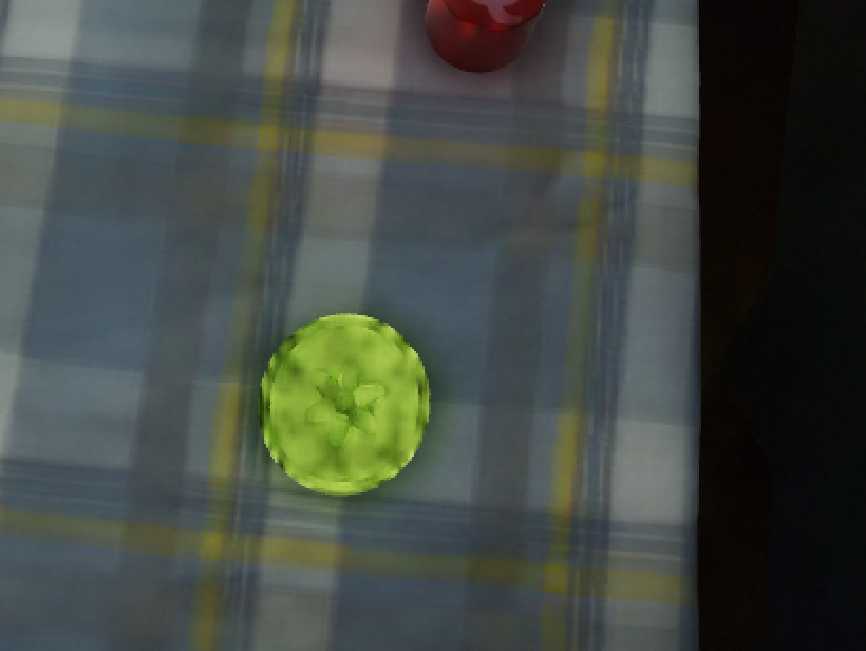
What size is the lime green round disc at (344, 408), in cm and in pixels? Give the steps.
Physical size ≈ 4.6 cm
Edge pixels: (344, 314), (344, 494)
Size in the image = 494 - 314 = 180 px
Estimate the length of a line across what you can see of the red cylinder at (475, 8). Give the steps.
Physical size ≈ 3.1 cm
Edge pixels: (426, 8), (542, 8)
Size in the image = 542 - 426 = 116 px
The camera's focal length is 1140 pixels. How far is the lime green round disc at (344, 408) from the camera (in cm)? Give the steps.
Depth = focal length · physical size / size in the image = 1140 · 4.6 / 180 = 29.1 cm
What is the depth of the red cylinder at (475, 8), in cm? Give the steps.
Depth = focal length · physical size / size in the image = 1140 · 3.1 / 116 = 30.5 cm
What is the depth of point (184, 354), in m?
0.301
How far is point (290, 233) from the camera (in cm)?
30.7
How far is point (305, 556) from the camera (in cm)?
29.1
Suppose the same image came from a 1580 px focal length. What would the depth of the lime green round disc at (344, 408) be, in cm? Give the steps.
Depth = focal length · physical size / size in the image = 1580 · 4.6 / 180 = 40.4 cm
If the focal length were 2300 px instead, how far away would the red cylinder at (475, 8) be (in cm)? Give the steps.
Depth = focal length · physical size / size in the image = 2300 · 3.1 / 116 = 61.5 cm
